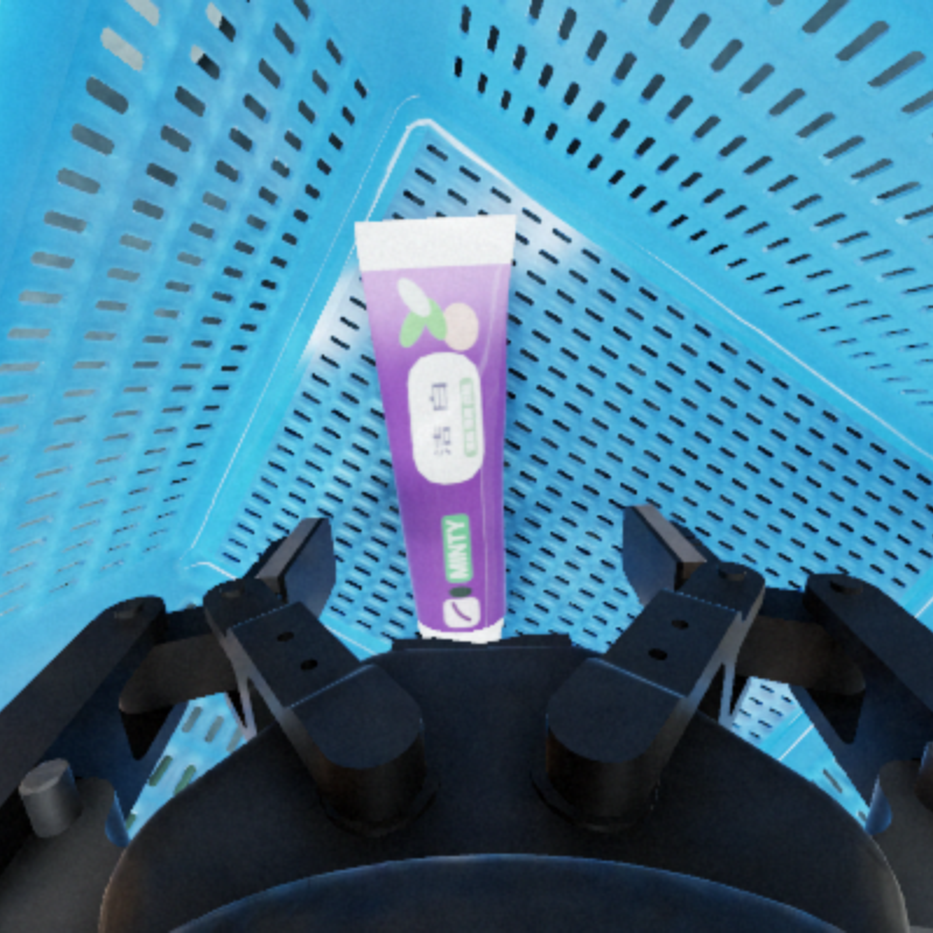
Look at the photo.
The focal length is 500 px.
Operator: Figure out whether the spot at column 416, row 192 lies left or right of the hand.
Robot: left
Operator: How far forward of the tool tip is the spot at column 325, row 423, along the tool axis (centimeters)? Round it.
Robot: 4 centimetres
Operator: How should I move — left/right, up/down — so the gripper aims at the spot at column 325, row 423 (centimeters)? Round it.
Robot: 6 centimetres to the left / 2 centimetres up
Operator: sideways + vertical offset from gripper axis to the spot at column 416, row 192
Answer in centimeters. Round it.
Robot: 2 centimetres to the left / 10 centimetres up
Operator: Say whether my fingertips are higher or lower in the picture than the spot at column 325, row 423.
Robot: lower
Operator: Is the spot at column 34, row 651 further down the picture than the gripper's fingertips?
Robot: yes
